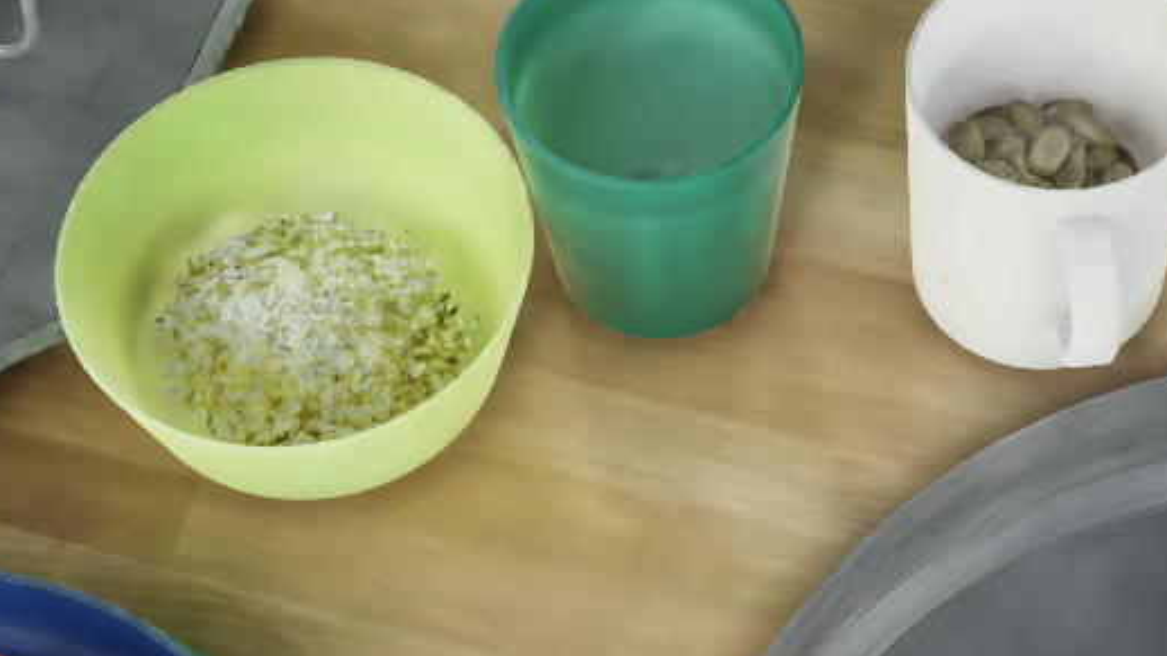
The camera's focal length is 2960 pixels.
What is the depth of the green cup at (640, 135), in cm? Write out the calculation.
Actual size ~ 7.0 cm
Opposite edges: (504, 111), (787, 162)
Apparent size = sqrt((787 - 504)**2 + (162 - 111)**2) = 288 px
Distance from the camera = focal length * actual size / apparent size = 2960 * 7.0 / 288 = 71.9 cm
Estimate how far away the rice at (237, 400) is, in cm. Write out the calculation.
Actual size ~ 2.6 cm
Opposite edges: (207, 427), (283, 362)
Apparent size = sqrt((283 - 207)**2 + (427 - 362)**2) = 100 px
Distance from the camera = focal length * actual size / apparent size = 2960 * 2.6 / 100 = 77.0 cm
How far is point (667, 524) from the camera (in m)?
0.742
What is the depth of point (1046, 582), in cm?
72.5
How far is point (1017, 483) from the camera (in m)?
0.731
